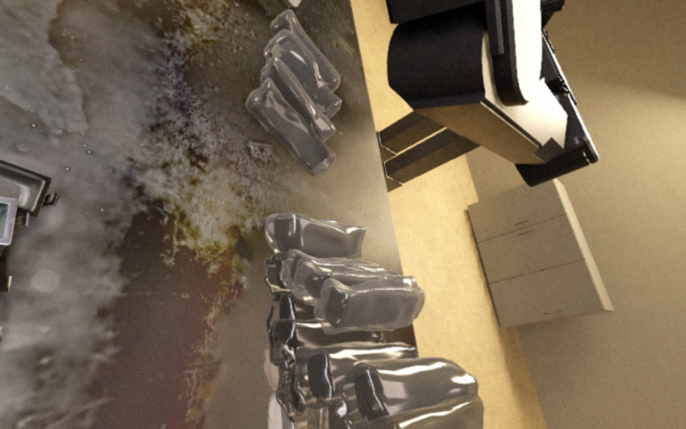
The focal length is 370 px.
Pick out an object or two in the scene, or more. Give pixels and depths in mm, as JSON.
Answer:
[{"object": "clear plastic packet", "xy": [308, 290], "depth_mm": 342}]

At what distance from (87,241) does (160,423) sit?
0.158 metres

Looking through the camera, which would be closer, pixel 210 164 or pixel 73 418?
pixel 73 418

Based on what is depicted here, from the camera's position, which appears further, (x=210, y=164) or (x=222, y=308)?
(x=210, y=164)

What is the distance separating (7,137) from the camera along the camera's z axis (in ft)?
0.959

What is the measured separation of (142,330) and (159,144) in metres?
0.186

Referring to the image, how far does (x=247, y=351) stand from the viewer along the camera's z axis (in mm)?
378

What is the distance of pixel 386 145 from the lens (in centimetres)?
98.2

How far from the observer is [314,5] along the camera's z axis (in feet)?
2.503

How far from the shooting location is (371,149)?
2.365ft

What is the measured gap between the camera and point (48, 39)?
1.124ft

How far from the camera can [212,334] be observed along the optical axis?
357 millimetres

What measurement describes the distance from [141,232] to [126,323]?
81 millimetres

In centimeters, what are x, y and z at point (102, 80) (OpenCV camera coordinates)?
(-23.6, -13.1, 36.7)

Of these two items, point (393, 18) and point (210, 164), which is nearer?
point (393, 18)

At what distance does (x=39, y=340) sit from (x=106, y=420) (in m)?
0.075

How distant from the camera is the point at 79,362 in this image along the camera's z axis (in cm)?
27.5

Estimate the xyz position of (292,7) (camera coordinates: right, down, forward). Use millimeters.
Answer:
(-93, -383, 693)
